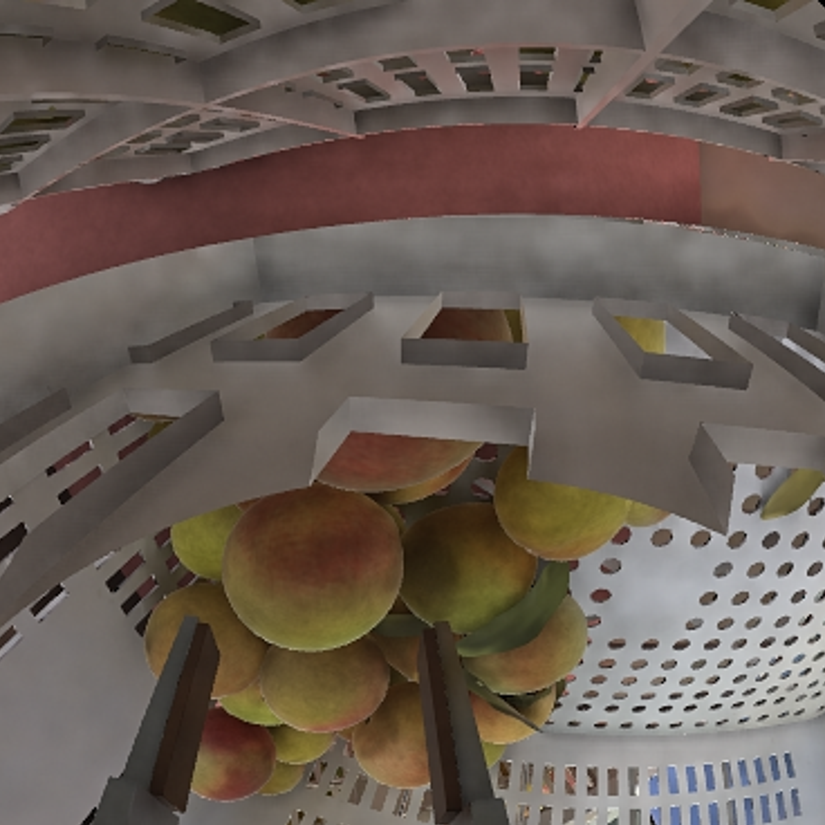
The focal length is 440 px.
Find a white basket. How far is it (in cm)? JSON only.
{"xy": [19, 400], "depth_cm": 2.8}
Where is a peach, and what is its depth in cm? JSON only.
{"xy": [288, 577], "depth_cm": 10.2}
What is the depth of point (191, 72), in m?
0.061
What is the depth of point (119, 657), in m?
0.176
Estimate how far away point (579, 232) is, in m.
0.043
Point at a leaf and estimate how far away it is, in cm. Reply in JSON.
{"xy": [496, 633], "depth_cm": 14.3}
